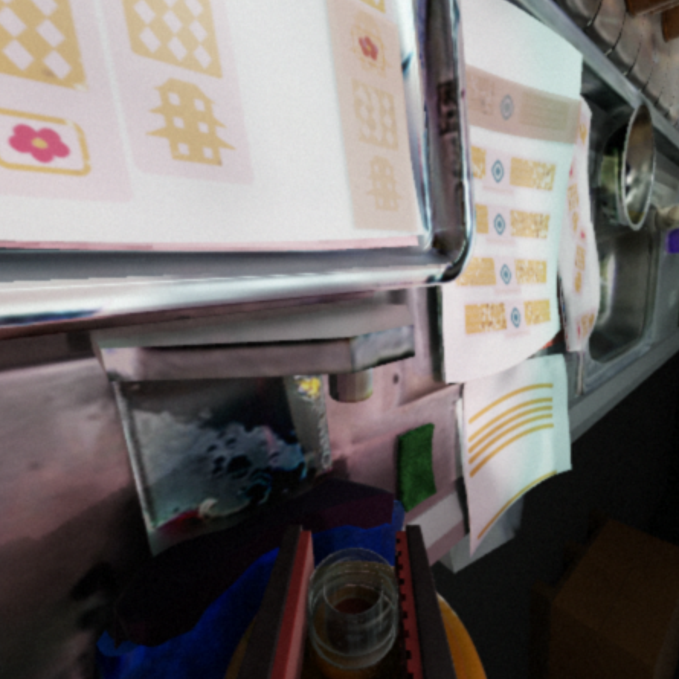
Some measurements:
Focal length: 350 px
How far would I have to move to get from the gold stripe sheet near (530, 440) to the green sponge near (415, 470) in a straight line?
about 199 mm
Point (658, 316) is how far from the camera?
about 780 mm
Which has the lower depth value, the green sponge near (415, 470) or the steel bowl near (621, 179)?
the green sponge
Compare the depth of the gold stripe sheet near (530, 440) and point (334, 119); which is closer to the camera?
point (334, 119)
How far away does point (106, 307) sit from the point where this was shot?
about 107 mm
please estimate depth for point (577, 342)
about 436 mm
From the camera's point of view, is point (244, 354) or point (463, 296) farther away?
point (463, 296)
